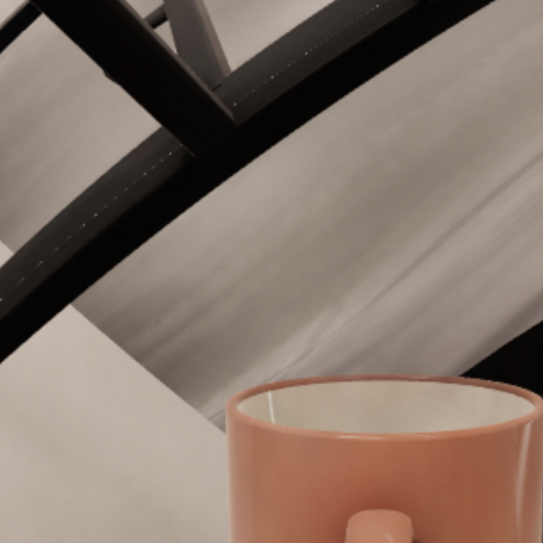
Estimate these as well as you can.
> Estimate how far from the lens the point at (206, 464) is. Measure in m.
0.680 m, roughly.
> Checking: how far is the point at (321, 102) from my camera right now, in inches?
5.5 in.
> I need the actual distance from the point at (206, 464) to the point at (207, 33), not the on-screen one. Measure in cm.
Best guess: 57.5 cm.
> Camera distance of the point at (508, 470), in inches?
Roughly 5.1 in.
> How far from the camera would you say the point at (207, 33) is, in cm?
About 17.4 cm from the camera.
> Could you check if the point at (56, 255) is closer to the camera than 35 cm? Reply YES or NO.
YES
